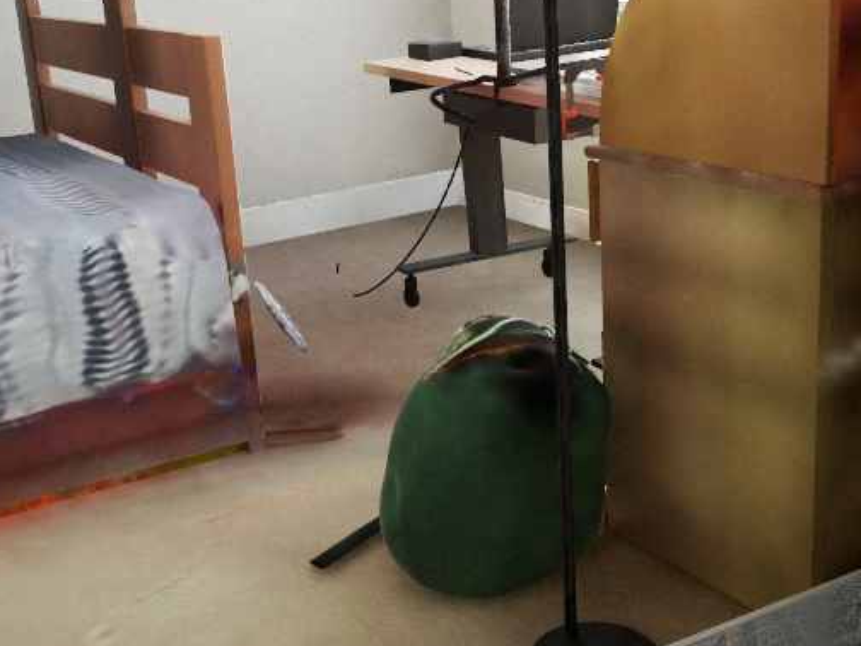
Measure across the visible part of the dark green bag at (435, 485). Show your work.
Real span ≈ 39.6 cm
Endpoints: (435, 361), (435, 590)
Apparent span = 590 − 361 = 229 px
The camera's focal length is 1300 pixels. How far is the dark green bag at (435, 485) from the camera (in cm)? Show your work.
Distance from the camera = focal length × real span / apparent span = 1300 × 39.6 / 229 = 224.8 cm
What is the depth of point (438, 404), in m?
2.208
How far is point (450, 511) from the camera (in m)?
2.158
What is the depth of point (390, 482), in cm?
228.5
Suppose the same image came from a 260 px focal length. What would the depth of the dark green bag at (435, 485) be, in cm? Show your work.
Distance from the camera = focal length × real span / apparent span = 260 × 39.6 / 229 = 45.0 cm
